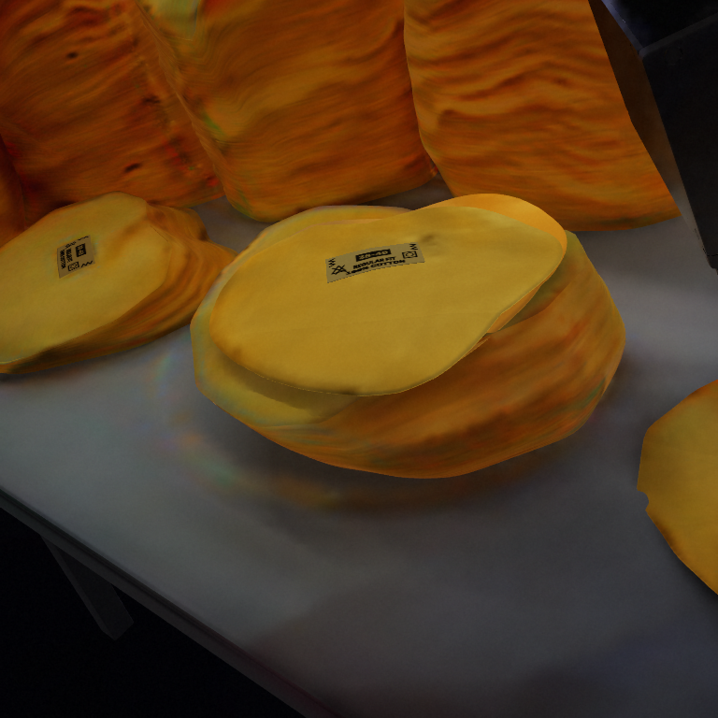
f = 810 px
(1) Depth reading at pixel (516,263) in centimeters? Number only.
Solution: 38.9
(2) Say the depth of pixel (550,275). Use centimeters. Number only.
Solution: 38.1
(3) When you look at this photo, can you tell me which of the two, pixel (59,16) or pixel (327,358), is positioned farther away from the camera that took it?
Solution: pixel (59,16)
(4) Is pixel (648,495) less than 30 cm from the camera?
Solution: No.
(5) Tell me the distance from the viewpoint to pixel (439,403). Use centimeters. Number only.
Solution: 35.9
